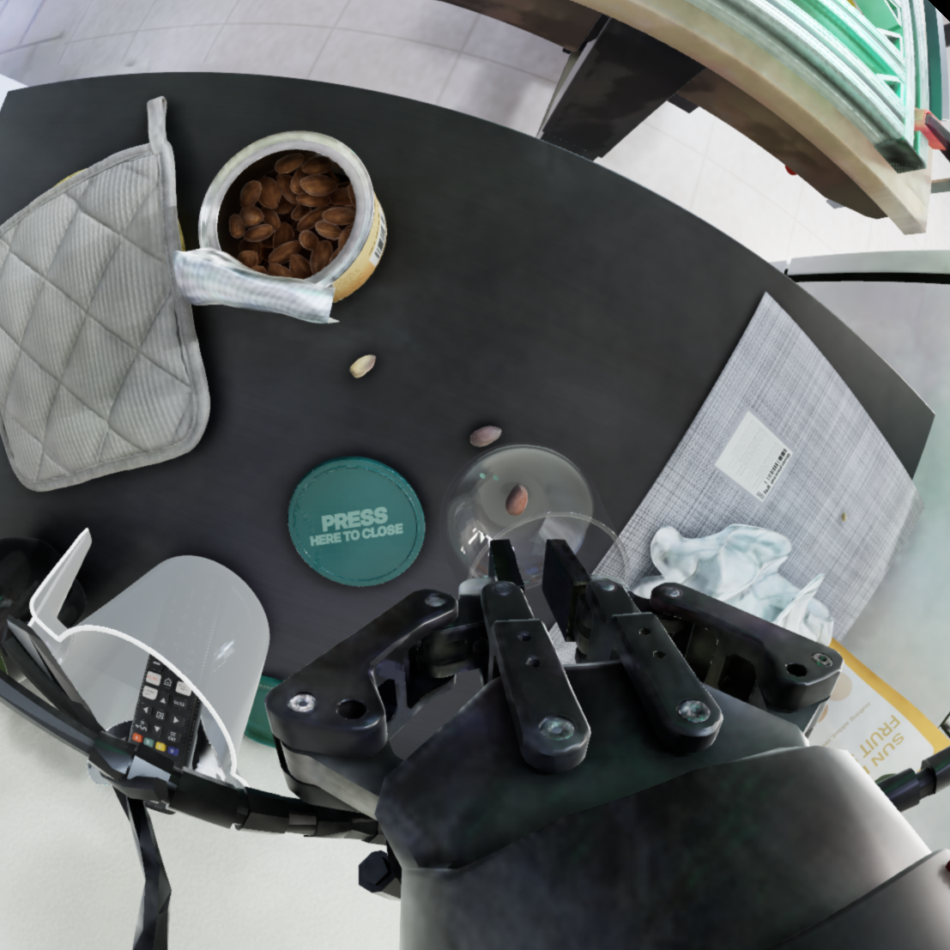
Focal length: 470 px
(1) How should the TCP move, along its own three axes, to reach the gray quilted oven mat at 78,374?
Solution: left by 0.268 m, up by 0.083 m, forward by 0.091 m
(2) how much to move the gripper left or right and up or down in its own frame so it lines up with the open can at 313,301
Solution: left by 0.085 m, up by 0.101 m
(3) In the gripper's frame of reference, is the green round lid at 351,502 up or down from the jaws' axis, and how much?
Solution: down by 0.010 m
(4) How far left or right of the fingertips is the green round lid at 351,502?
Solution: left by 0.086 m
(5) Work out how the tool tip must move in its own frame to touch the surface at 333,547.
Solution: left by 0.101 m, down by 0.041 m, forward by 0.115 m
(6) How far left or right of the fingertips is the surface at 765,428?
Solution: right by 0.197 m
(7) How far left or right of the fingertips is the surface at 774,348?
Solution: right by 0.197 m
